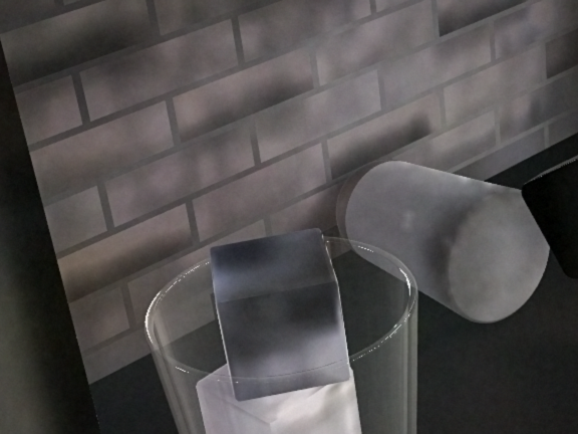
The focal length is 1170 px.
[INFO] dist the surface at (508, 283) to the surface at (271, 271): 111 mm
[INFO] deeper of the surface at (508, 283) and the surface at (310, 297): the surface at (508, 283)
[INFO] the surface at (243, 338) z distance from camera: 195 mm
